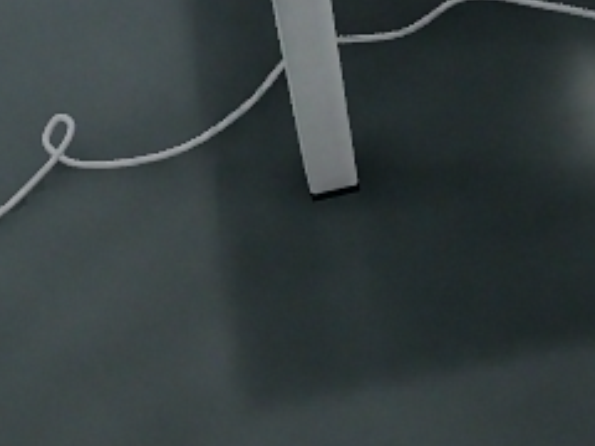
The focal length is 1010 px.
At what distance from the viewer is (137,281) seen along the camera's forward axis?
1.031m

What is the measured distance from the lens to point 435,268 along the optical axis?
98.0 cm

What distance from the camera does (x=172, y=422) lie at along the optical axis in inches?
34.94

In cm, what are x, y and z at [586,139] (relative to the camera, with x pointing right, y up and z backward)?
(29.2, 8.4, -108.4)

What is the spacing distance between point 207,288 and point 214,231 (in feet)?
0.276

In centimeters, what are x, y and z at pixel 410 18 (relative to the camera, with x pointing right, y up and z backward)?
(13.8, 25.5, -131.1)

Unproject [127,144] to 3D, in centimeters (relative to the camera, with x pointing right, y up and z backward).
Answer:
(-20.6, 9.4, -121.2)

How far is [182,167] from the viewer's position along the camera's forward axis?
1.162m

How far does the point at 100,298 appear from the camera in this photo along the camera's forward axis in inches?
40.18

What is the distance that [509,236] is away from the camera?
997 millimetres

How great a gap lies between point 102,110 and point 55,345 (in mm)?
398

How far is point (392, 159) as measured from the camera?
1110 mm

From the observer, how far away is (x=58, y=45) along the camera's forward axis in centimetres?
141.8

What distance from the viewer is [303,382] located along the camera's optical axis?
2.952 feet

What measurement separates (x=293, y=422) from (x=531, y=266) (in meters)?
0.271

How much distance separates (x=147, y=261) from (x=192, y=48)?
0.404 m

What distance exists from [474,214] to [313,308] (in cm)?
19.2
